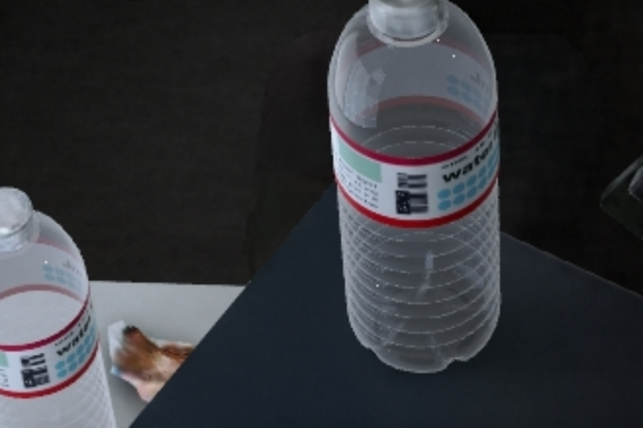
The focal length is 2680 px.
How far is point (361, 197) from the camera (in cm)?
102.0
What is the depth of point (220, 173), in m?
2.447
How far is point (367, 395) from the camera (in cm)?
109.1
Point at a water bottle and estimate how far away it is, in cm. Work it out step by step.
Location: (398, 161)
Edge pixels: (337, 191), (497, 183)
Size in the image = sqrt((497 - 337)^2 + (191 - 183)^2) = 160 px
Physical size: about 6.1 cm
Distance from the camera = focal length * physical size / size in the image = 2680 * 6.1 / 160 = 102.2 cm
